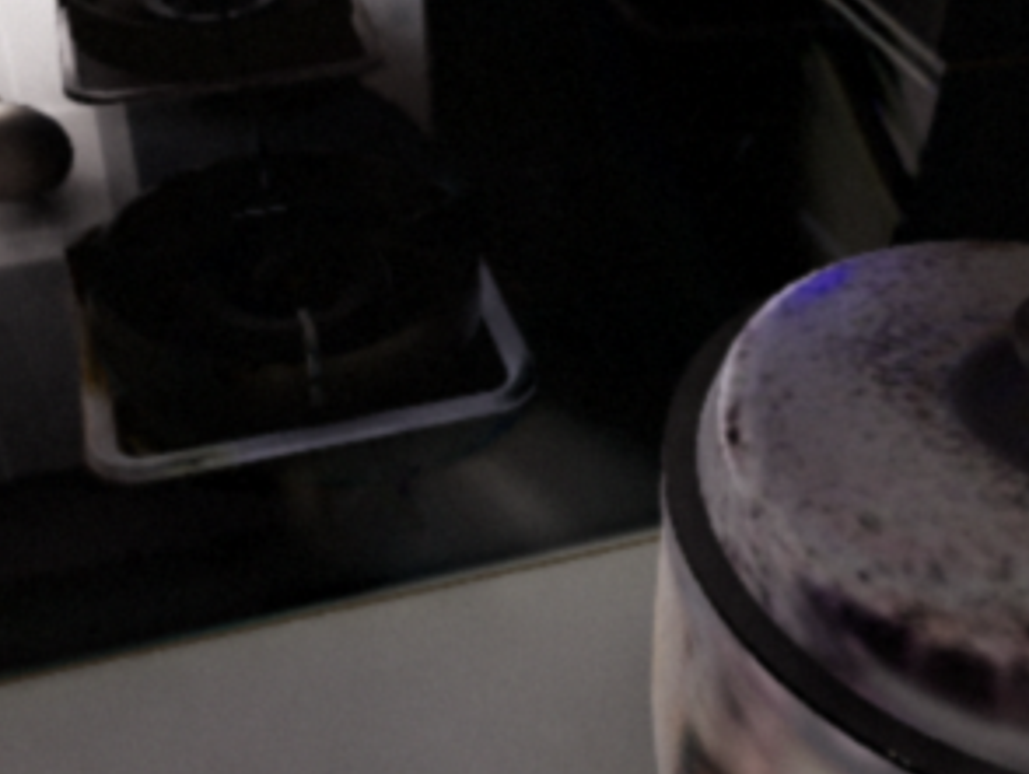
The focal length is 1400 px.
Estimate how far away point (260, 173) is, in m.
0.928
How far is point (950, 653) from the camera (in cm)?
37.0
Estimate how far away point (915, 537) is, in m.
0.397
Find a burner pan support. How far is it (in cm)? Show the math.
Location: (194, 201)
Edge pixels: (101, 229), (465, 348)
Size in the image = √((465 − 101)² + (348 − 229)²) = 383 px
True size ≈ 23.8 cm
Distance = focal length × true size ÷ size in the image = 1400 × 23.8 ÷ 383 = 87.0 cm
